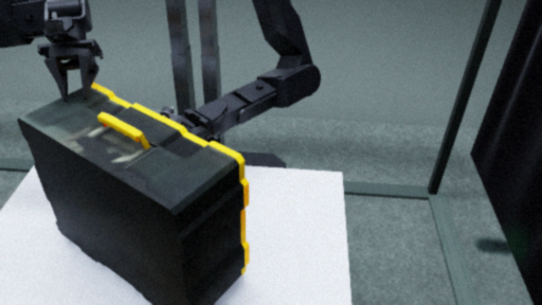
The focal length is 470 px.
Identify the one closer to the camera: the spot at column 156, row 114 or the spot at column 190, row 94.
A. the spot at column 156, row 114
B. the spot at column 190, row 94
A
Identify the one closer to the camera: the spot at column 285, row 178 or the spot at column 115, row 124.
A. the spot at column 115, row 124
B. the spot at column 285, row 178
A
Identify the one closer to the camera: the spot at column 91, row 68 or the spot at column 249, row 235.
A. the spot at column 249, row 235
B. the spot at column 91, row 68
B
Could you estimate how far the spot at column 87, row 123 is from the camera?
A. 82 cm
B. 43 cm
A
how far away is the spot at column 87, row 123 from the spot at column 249, row 235
A. 64 cm
B. 42 cm
B
Measure the spot at column 156, row 114 to the spot at column 91, row 68, straight line.
A. 17 cm
B. 11 cm
C. 8 cm
A
